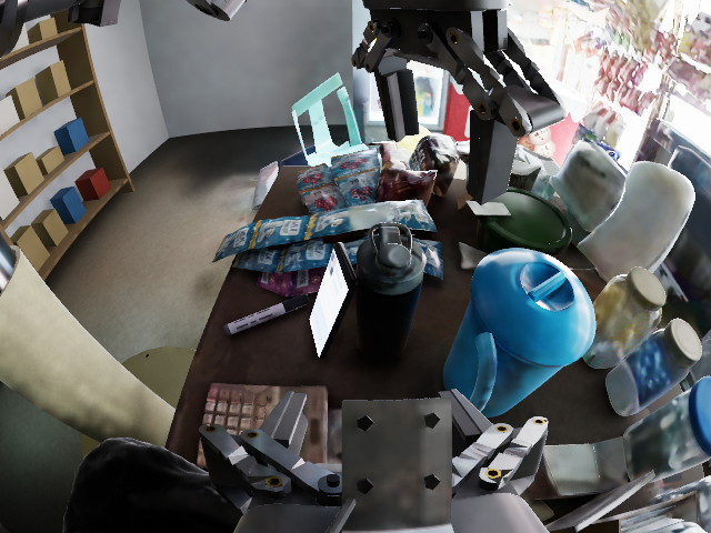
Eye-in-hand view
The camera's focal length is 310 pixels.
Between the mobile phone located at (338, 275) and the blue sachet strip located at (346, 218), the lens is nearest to the mobile phone.
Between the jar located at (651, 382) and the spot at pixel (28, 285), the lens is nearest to the spot at pixel (28, 285).
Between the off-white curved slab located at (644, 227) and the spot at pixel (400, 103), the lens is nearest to the spot at pixel (400, 103).
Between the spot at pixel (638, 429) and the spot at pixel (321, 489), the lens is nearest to the spot at pixel (321, 489).
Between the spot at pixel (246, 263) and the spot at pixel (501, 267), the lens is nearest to the spot at pixel (501, 267).
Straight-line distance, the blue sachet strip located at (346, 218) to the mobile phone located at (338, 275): 7.3 inches.
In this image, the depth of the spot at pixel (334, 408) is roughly 14.6 inches.
